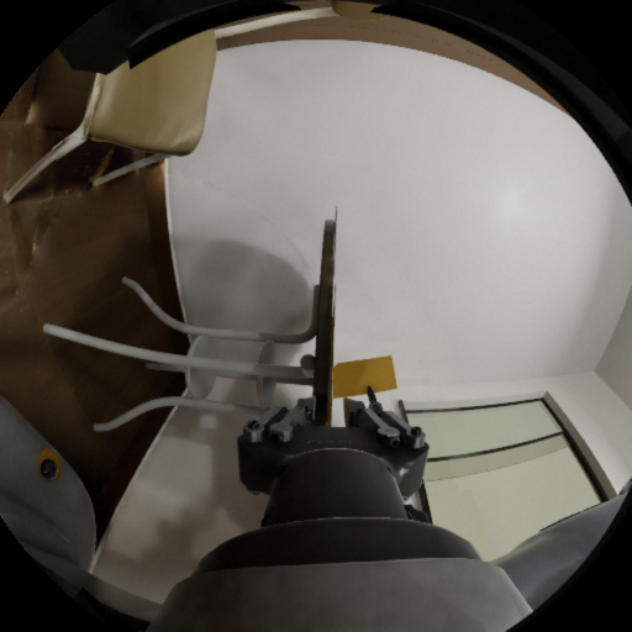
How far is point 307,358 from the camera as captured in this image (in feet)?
1.324

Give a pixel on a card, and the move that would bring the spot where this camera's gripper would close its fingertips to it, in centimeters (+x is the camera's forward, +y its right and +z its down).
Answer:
[348, 382], offset (52.9, 8.6, 12.3)

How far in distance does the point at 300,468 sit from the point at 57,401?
84.6 cm

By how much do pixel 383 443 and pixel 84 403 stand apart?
91.7 cm

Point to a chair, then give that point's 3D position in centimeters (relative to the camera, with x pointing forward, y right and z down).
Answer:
(136,112), at (25.1, -29.1, -32.9)

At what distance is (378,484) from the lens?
63mm

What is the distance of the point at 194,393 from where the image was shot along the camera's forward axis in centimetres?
59.1

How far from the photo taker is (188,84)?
1.072ft

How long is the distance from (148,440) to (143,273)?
673 mm

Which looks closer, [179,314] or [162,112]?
[162,112]

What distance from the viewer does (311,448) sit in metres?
0.105

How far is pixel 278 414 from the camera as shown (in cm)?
13.7

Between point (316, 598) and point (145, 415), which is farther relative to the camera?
point (145, 415)

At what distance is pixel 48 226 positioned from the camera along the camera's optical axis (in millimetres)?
391

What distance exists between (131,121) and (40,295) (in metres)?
0.523

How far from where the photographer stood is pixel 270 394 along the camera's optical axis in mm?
652

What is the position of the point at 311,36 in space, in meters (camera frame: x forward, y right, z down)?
(0.515, -0.015, -0.976)

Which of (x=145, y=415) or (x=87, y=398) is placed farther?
(x=145, y=415)

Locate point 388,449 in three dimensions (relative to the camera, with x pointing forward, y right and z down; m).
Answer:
(0.104, 0.033, 0.062)
